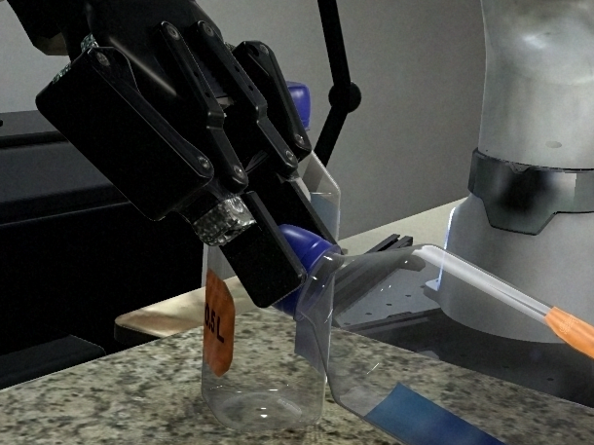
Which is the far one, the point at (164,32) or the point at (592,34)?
the point at (592,34)
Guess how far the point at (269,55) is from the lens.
460 millimeters
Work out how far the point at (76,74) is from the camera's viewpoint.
349 millimeters
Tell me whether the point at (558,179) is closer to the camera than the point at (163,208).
no
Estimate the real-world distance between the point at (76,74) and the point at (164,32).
51 millimeters
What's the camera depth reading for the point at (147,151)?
359 millimeters
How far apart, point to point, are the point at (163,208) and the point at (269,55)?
117 millimeters
